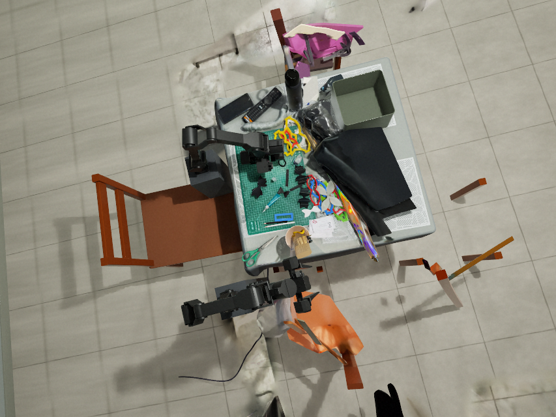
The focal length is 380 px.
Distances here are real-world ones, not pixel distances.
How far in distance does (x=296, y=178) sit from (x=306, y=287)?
23.75 inches

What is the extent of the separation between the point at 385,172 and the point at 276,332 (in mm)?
829

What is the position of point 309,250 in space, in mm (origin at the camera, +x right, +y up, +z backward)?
(111, -147, -1333)

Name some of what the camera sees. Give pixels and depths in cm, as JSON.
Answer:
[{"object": "green cutting mat", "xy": [257, 217], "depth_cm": 168.2}, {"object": "black plastic bag", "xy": [312, 115], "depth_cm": 163.0}, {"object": "black faux leather sheet", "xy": [353, 152], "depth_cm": 159.8}, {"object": "white business card", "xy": [320, 221], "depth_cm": 164.1}, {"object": "black smartphone", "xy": [231, 109], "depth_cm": 176.4}, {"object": "grey-green plastic tub", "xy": [360, 106], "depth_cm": 171.1}]

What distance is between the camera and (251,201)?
1696 millimetres

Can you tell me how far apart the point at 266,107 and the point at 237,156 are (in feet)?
0.84

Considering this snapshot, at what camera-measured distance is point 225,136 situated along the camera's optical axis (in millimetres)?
1373

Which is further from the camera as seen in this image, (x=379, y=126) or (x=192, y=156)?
(x=379, y=126)

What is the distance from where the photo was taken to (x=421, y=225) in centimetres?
160.5

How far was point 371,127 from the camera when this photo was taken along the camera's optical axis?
1.65 meters

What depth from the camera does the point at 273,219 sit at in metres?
1.67

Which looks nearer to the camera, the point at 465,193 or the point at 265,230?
the point at 265,230

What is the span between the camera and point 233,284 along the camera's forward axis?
1.65 metres

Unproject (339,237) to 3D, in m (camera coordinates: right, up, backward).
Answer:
(0.263, -0.124, -1.632)

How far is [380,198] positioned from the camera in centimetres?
155.1

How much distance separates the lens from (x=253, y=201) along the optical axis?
169.5 cm

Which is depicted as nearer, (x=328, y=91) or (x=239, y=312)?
(x=239, y=312)

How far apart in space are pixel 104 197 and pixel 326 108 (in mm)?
1060
